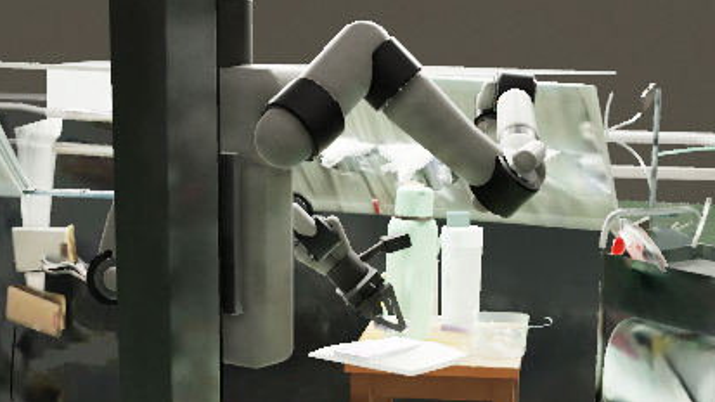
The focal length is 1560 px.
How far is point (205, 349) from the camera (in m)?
2.123
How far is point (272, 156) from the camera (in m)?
2.033
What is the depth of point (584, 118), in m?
2.851
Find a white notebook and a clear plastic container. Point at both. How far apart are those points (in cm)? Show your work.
White notebook: at (409, 366), depth: about 238.7 cm
Clear plastic container: at (511, 328), depth: about 249.4 cm
Gap across the image: about 17.5 cm
Depth gap = 249.4 - 238.7 = 10.7 cm
Straight-line distance = sqrt(gap across the image^2 + depth gap^2) = sqrt(17.5^2 + 10.7^2) = 20.5 cm
